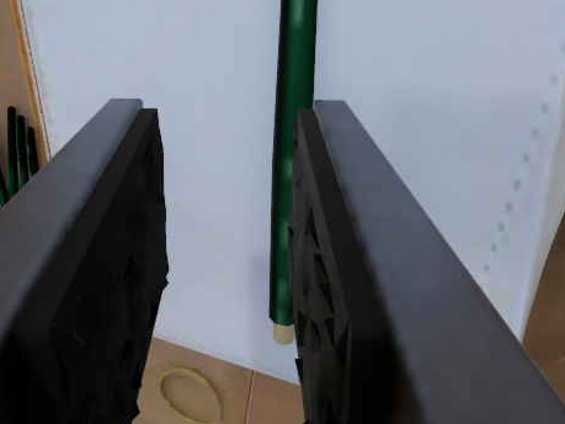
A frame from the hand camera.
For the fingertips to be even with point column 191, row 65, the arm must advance 0.04m.
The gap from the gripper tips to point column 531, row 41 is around 0.05m.
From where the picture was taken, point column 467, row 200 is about 0.10m away.
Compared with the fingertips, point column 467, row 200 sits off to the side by 0.04m right.
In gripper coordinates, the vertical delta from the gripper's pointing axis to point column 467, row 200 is 0.01m down.
